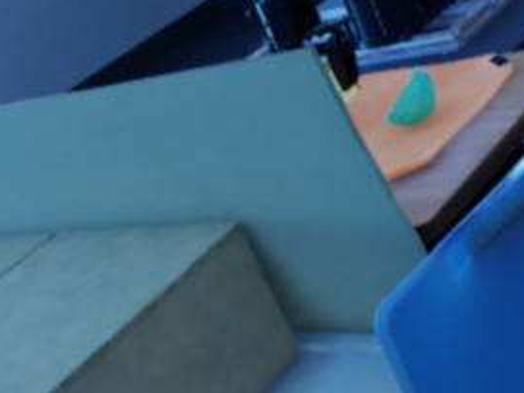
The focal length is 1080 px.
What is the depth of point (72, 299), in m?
0.886
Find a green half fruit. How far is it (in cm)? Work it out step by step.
Pixel: (418, 90)
Edge pixels: (403, 125), (431, 78)
Span in the image = √((431 - 403)² + (125 - 78)²) = 55 px
True span ≈ 4.9 cm
Distance = focal length · true span / span in the image = 1080 · 4.9 / 55 = 96.2 cm
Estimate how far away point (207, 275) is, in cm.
86.9
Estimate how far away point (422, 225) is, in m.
0.818
